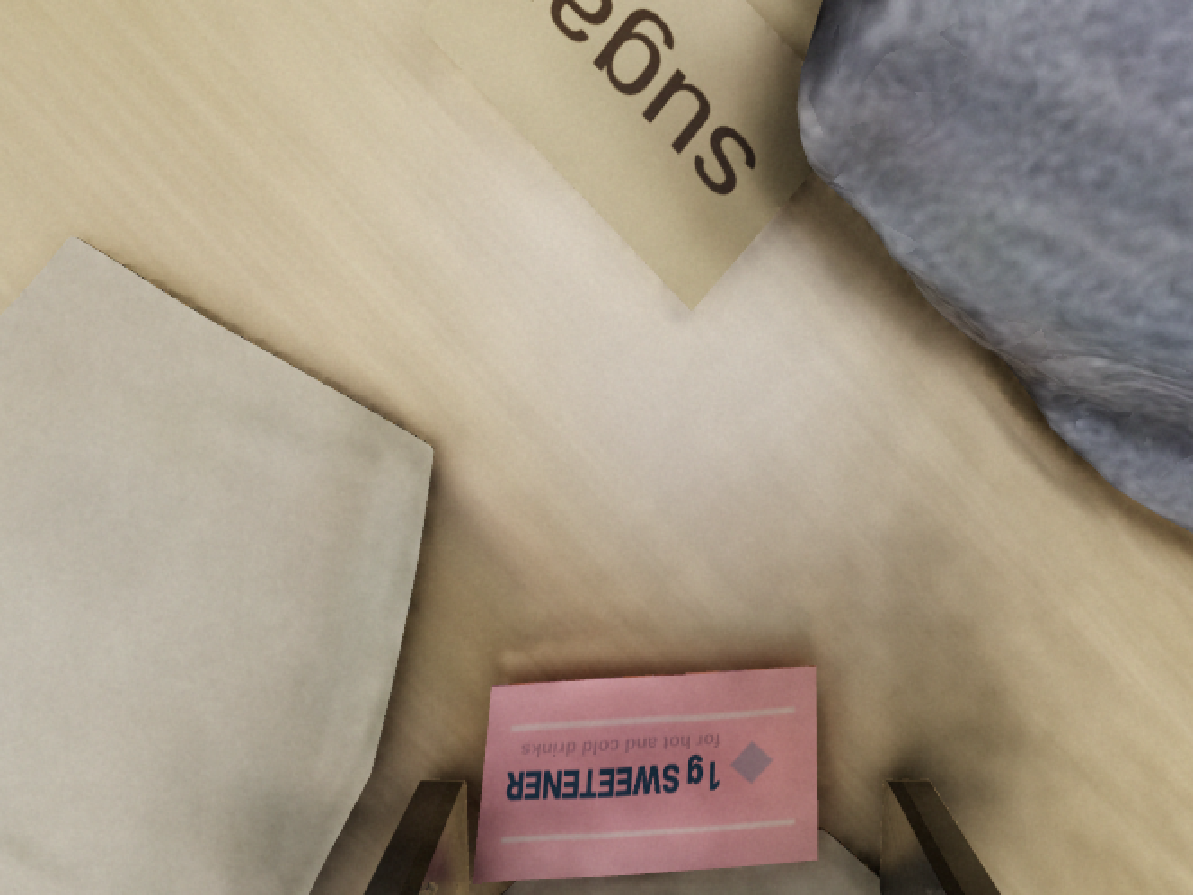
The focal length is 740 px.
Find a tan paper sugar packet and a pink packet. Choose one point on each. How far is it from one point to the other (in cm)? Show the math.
Tan paper sugar packet: at (586, 78), depth: about 11.4 cm
Pink packet: at (683, 743), depth: about 12.1 cm
Difference across the image: about 10.8 cm
Depth difference = 12.1 - 11.4 = 0.7 cm
Straight-line distance = sqrt(difference across the image^2 + depth difference^2) = sqrt(10.8^2 + 0.7^2) = 10.8 cm
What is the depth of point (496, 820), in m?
0.121
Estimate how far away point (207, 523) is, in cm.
12.1
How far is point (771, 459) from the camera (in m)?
0.124
